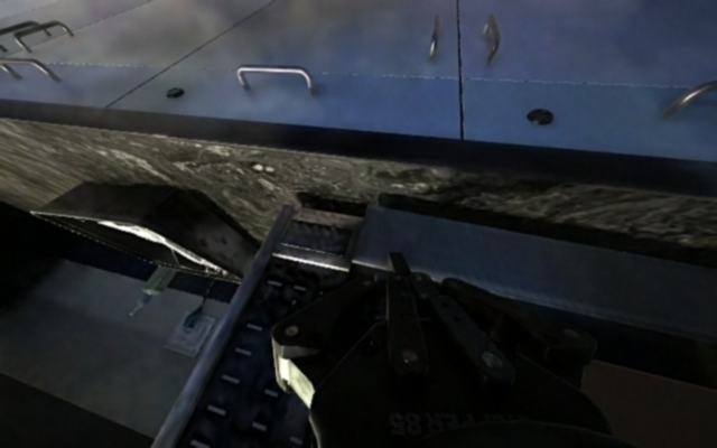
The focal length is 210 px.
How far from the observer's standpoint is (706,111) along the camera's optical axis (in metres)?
0.215

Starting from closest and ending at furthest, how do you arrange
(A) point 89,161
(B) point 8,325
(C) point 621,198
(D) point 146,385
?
(C) point 621,198 → (A) point 89,161 → (D) point 146,385 → (B) point 8,325

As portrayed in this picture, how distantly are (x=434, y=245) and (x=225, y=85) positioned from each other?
380mm

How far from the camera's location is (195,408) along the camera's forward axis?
5.80 inches

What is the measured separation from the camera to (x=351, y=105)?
10.40 inches

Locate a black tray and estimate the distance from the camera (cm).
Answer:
[68,210], 32.7 cm

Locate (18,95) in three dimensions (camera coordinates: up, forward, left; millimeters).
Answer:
(214, 346, 567)

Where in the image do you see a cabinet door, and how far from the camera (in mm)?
(124,40), 474 mm

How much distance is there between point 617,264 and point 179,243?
1.622 ft

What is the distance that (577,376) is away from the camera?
0.072 m

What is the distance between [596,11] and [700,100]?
315 mm

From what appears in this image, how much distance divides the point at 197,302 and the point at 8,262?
2.234 ft

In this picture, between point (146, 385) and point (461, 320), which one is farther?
point (146, 385)

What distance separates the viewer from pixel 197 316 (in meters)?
0.695

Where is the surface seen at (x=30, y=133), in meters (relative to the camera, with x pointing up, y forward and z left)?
(0.126, 0.290, 0.457)

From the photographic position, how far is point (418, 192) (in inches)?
8.08

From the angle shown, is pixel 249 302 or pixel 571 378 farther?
pixel 249 302

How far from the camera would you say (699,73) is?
25.4 centimetres

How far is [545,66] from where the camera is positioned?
0.942 feet
